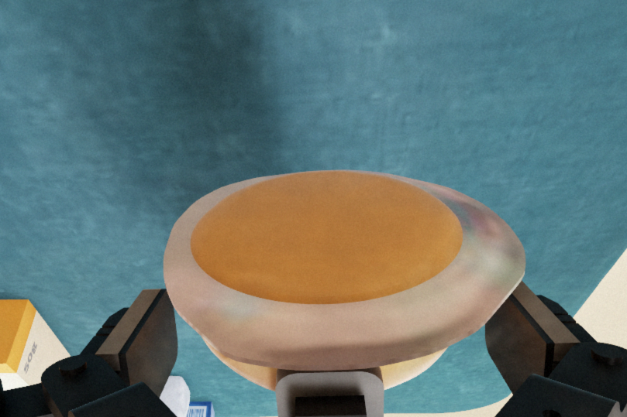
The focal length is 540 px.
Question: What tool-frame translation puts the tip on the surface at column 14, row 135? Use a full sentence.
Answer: In the tool frame, the surface at column 14, row 135 is offset from the fingertips by 21 cm to the left, 2 cm up and 21 cm forward.

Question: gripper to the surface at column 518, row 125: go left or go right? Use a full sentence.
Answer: Horizontally, the surface at column 518, row 125 is offset from the gripper to the right.

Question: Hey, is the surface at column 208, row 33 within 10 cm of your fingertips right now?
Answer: no

